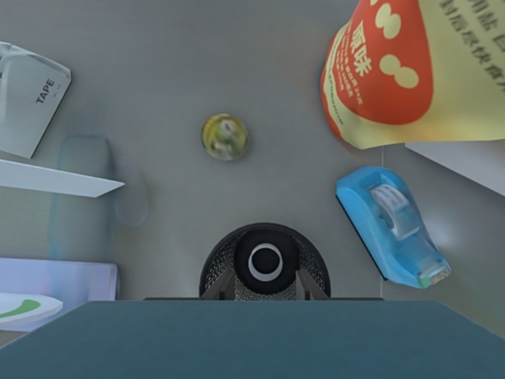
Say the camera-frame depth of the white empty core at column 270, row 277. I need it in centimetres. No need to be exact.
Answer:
About 24 centimetres
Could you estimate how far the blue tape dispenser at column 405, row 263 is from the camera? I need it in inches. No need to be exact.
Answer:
About 8 inches
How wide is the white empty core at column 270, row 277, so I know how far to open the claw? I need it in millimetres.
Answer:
About 35 millimetres
